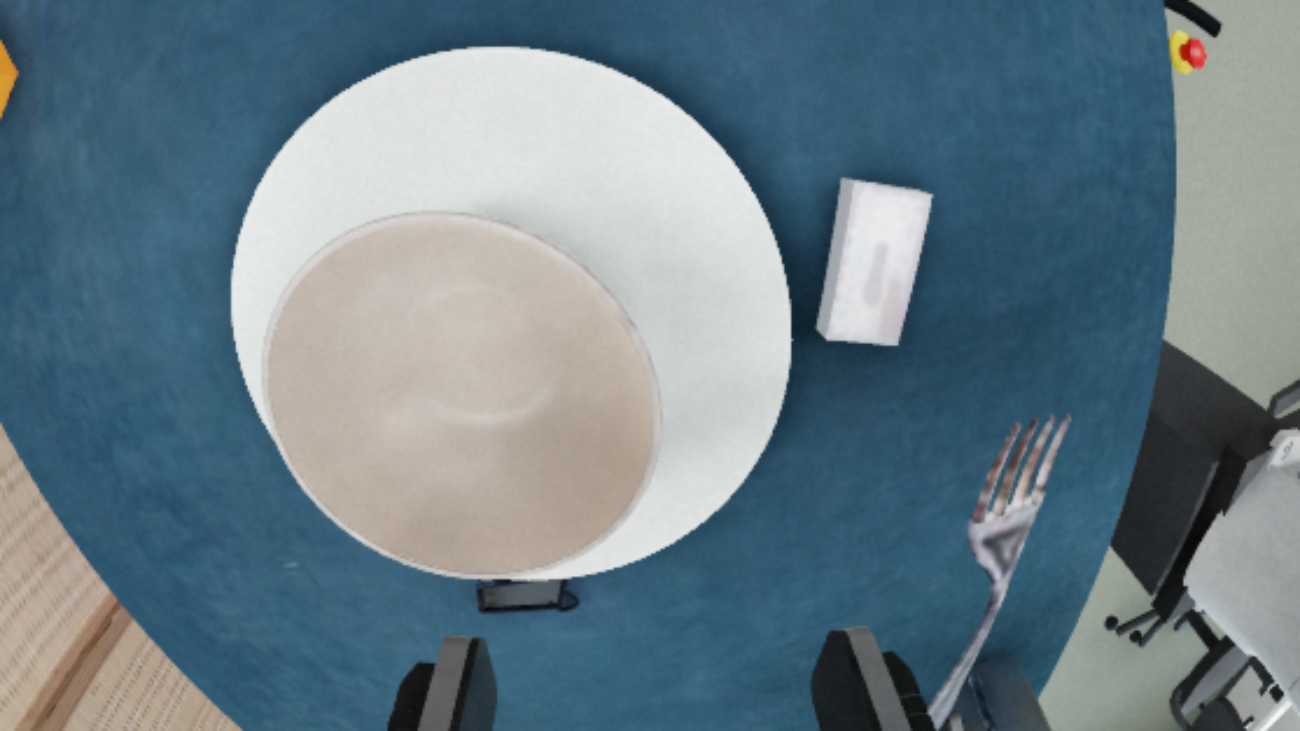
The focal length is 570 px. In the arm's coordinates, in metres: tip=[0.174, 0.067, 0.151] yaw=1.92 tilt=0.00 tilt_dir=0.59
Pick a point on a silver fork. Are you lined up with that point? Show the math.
Silver fork: pixel (986, 535)
Going straight down, the gripper lands at: (644, 459)
Offset right in the image ≈ 0.097 m
Offset up in the image ≈ -0.008 m
Image right, in the arm's axes = (cos(yaw), sin(yaw)) = (cos(1.92), sin(1.92)) = (-0.342, 0.940)
Image up, in the arm's axes = (-sin(yaw), cos(yaw)) = (-0.940, -0.342)
Move = offset right × image right + offset up × image up = 0.097 × (-0.342, 0.940) + (-0.008) × (-0.940, -0.342) = (-0.026, 0.094) m
New position = tip + move = (0.174, 0.067) + (-0.026, 0.094) = (0.148, 0.161) m
Distance to move = √((-0.026)² + 0.094²) = 0.098 m
Lined up (within 0.02 m)? 0.098 ≥ 0.02, so no
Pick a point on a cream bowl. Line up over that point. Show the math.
Cream bowl: pixel (442, 360)
Going straight down, the gripper lands at: (644, 459)
Offset right in the image ≈ -0.071 m
Offset up in the image ≈ 0.010 m
Image right, in the arm's axes = (cos(yaw), sin(yaw)) = (cos(1.92), sin(1.92)) = (-0.342, 0.940)
Image up, in the arm's axes = (-sin(yaw), cos(yaw)) = (-0.940, -0.342)
Move = offset right × image right + offset up × image up = -0.071 × (-0.342, 0.940) + 0.010 × (-0.940, -0.342) = (0.015, -0.070) m
New position = tip + move = (0.174, 0.067) + (0.015, -0.070) = (0.189, -0.003) m
Distance to move = √(0.015² + (-0.070)²) = 0.072 m
Lined up before moving (within 0.02 m)? 0.072 ≥ 0.02, so no
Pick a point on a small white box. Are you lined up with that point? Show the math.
Small white box: pixel (860, 255)
Going straight down, the gripper lands at: (644, 459)
Offset right in the image ≈ 0.075 m
Offset up in the image ≈ 0.049 m
Image right, in the arm's axes = (cos(yaw), sin(yaw)) = (cos(1.92), sin(1.92)) = (-0.342, 0.940)
Image up, in the arm's axes = (-sin(yaw), cos(yaw)) = (-0.940, -0.342)
Move = offset right × image right + offset up × image up = 0.075 × (-0.342, 0.940) + 0.049 × (-0.940, -0.342) = (-0.072, 0.054) m
New position = tip + move = (0.174, 0.067) + (-0.072, 0.054) = (0.102, 0.121) m
Distance to move = √((-0.072)² + 0.054²) = 0.090 m
Lined up (within 0.02 m)? 0.090 ≥ 0.02, so no
